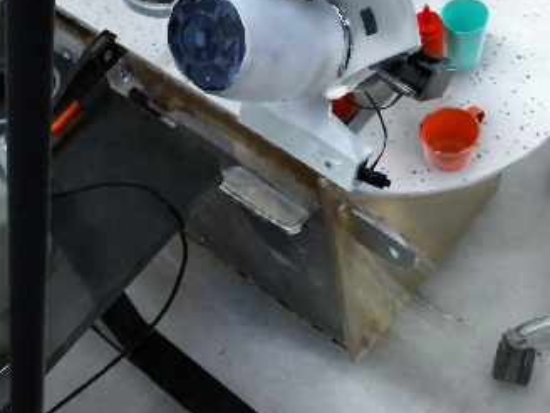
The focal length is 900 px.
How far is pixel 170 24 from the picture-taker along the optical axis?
25.35 inches

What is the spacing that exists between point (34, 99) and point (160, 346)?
1.140 metres

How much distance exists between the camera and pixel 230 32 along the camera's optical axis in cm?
61.6

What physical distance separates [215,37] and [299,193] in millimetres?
424

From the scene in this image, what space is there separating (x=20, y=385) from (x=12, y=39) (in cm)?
17.4

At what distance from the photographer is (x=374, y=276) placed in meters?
1.240

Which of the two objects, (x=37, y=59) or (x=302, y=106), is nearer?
(x=37, y=59)

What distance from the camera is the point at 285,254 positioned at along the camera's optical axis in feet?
4.101

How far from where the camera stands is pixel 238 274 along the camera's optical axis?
58.81 inches

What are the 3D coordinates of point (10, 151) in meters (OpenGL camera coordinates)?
(-0.095, 0.020, -0.320)

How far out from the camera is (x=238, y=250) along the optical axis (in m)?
1.401

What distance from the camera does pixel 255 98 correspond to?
0.672m

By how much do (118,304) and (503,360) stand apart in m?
0.567

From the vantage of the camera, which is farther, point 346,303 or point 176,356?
point 176,356

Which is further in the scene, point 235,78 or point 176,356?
point 176,356

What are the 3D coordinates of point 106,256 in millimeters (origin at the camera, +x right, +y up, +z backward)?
(-143, -42, -759)

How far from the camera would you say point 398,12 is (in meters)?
0.712
